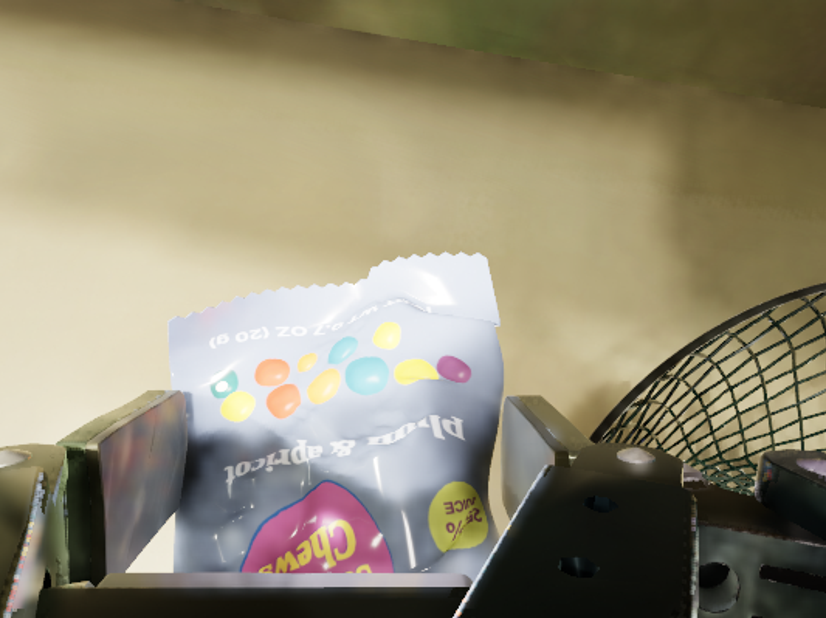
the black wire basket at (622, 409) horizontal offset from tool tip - 65 mm to the right
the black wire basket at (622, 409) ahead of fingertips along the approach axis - 25 mm
